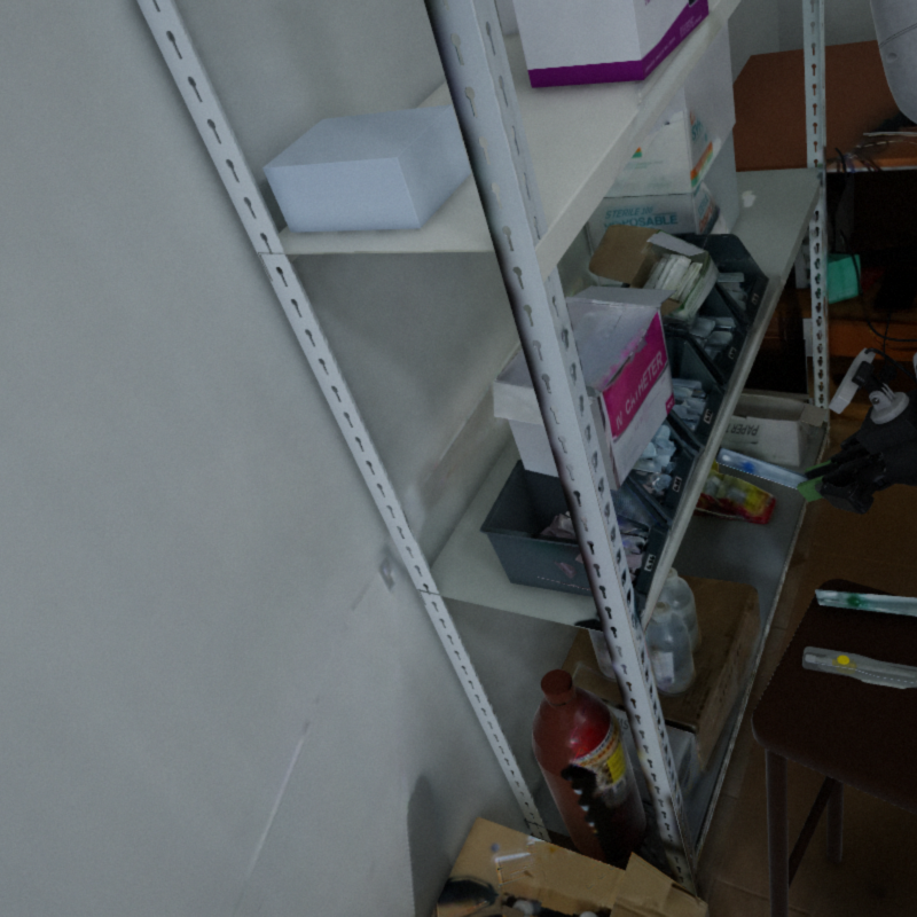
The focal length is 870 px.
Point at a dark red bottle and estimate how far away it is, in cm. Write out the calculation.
Pixel: (601, 792)
Endpoints: (550, 790), (630, 760)
Apparent span = sqrt((630 - 550)**2 + (790 - 760)**2) = 85 px
Real span ~ 13.8 cm
Depth = focal length * real span / apparent span = 870 * 13.8 / 85 = 141.2 cm
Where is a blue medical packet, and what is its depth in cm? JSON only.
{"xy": [791, 481], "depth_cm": 101.7}
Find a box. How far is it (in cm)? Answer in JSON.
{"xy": [375, 190], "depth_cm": 79.9}
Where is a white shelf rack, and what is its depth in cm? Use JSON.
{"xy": [515, 156], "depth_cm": 67.3}
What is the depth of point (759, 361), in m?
2.158
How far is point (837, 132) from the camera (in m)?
1.903
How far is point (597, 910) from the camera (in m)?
1.284
